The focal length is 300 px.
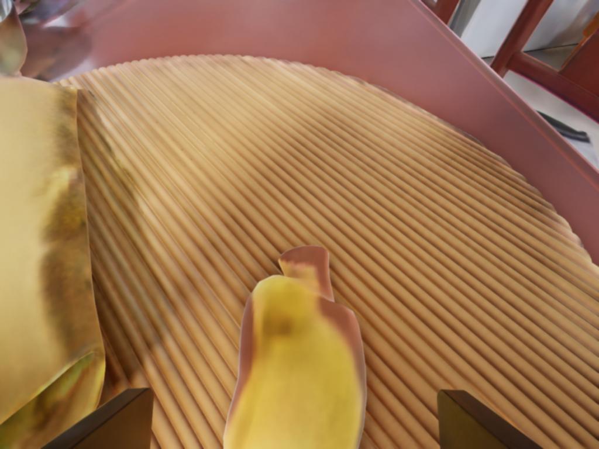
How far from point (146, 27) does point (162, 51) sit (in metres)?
0.057

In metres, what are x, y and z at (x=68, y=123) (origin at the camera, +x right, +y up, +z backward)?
(-0.157, 0.068, -0.204)

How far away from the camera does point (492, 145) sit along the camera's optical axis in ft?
0.802

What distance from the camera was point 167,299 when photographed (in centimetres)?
16.1

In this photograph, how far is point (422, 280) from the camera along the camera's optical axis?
163mm

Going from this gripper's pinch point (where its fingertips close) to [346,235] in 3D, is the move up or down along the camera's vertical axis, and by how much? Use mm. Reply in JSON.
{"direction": "up", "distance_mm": 47}

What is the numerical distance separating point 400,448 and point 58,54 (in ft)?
1.419

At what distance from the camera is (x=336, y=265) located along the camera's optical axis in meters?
0.169

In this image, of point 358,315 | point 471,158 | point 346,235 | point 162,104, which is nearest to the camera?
point 358,315

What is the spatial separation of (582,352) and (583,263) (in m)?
0.052

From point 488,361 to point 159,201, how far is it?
0.203 m

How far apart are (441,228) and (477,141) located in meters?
0.091

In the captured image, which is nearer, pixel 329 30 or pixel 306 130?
pixel 306 130

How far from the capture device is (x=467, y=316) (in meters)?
0.152

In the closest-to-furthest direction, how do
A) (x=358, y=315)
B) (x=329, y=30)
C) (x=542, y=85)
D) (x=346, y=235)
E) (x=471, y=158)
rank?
(x=358, y=315) < (x=346, y=235) < (x=471, y=158) < (x=329, y=30) < (x=542, y=85)

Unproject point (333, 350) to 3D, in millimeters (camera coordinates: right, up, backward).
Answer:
(13, -47, -112)

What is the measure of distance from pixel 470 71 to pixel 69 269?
362 mm

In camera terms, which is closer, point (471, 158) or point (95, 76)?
point (471, 158)

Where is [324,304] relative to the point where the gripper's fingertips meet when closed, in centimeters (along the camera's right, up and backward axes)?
(1.1, 2.1, -3.6)

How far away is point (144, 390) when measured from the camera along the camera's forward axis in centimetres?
7.3

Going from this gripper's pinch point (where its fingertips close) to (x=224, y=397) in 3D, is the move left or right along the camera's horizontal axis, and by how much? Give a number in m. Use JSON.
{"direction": "left", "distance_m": 0.033}

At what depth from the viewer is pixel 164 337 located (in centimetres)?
14.8

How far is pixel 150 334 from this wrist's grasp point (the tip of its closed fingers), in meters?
0.097

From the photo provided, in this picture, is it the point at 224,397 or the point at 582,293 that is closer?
the point at 224,397

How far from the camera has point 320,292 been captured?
132 mm

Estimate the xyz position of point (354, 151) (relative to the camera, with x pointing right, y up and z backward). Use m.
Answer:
(0.040, 0.053, -0.219)

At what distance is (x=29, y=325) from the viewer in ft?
0.355
